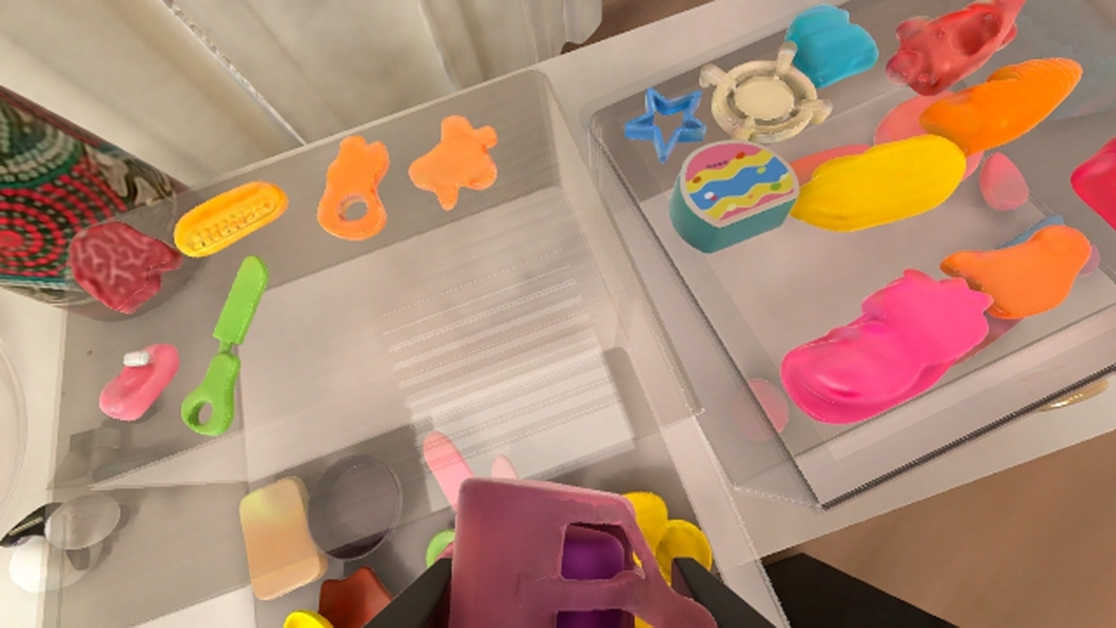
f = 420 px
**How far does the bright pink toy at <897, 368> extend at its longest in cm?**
8.8 cm

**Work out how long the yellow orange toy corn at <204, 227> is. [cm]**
6.7 cm

